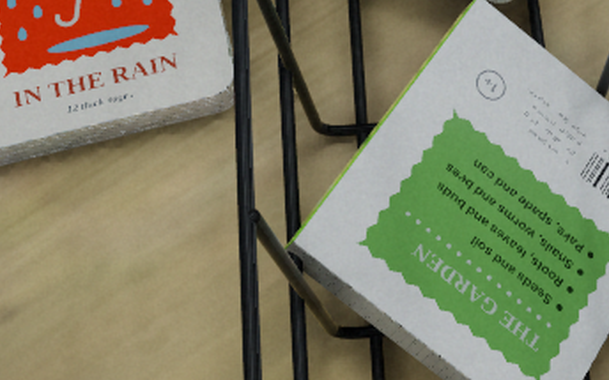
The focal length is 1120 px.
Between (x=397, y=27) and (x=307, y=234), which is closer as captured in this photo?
(x=307, y=234)

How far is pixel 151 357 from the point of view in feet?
1.136

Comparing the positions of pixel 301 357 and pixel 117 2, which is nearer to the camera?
pixel 301 357

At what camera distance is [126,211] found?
0.365 meters

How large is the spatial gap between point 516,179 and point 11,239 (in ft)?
0.531

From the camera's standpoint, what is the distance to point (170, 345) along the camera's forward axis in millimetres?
347

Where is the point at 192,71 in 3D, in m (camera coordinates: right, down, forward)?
(-0.036, -0.038, 0.364)

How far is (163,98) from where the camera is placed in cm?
36.2

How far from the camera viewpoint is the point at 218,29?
0.369 metres

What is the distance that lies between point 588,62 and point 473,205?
0.084 meters

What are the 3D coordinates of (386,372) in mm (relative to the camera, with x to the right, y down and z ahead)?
(25, 55, 336)

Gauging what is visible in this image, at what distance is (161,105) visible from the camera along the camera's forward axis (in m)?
0.361

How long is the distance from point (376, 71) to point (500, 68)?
0.056 metres

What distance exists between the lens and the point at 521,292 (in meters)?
0.307

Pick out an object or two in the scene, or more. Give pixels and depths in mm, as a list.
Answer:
- black wire rack (239, 18): 257 mm

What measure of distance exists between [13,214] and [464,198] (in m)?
0.149

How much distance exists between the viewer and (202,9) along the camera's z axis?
372mm
